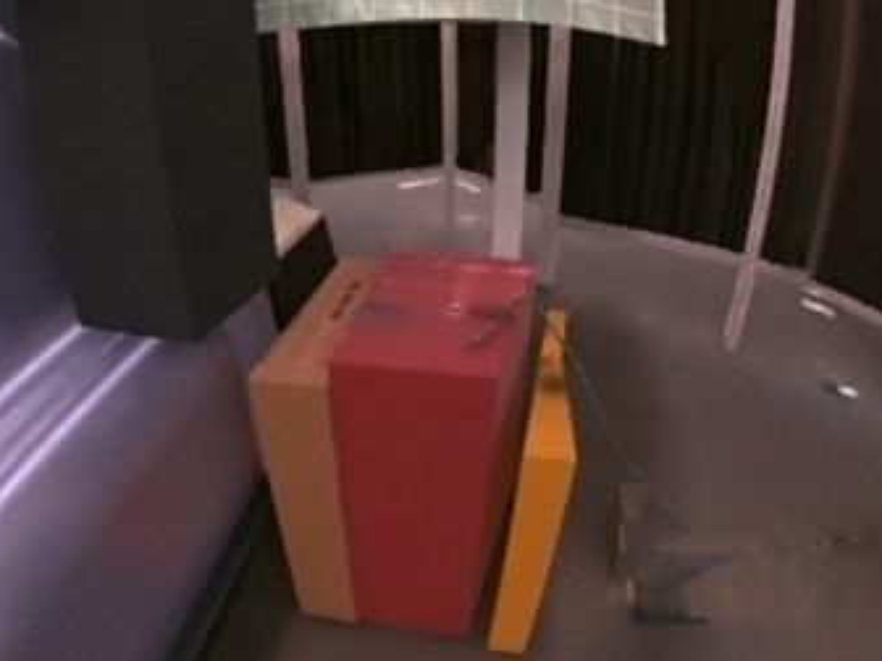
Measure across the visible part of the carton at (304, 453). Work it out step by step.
Actual span ≈ 43.8 cm
Endpoints: (294, 586), (324, 215)
Apparent span = √((324 - 294)² + (586 - 215)²) = 372 px
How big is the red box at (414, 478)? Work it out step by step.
Actual span ≈ 43.0 cm
Endpoints: (398, 626), (439, 254)
Apparent span = √((439 - 398)² + (626 - 254)²) = 374 px
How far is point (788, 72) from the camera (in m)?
0.810
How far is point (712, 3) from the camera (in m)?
0.856
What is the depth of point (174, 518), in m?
0.432
